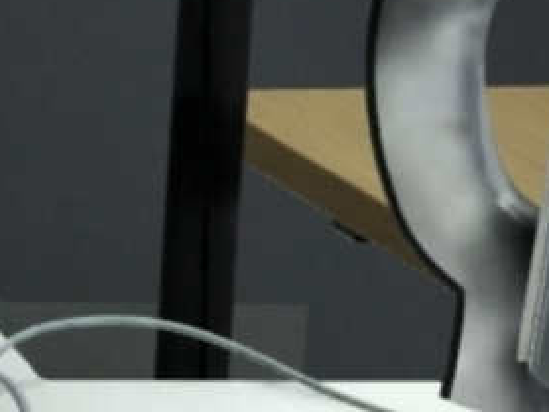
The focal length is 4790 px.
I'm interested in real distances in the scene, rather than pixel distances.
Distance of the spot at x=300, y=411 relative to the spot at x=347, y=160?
About 126cm apart.
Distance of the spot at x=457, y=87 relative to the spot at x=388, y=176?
About 4cm apart.
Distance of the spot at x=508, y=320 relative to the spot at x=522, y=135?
About 151cm apart.
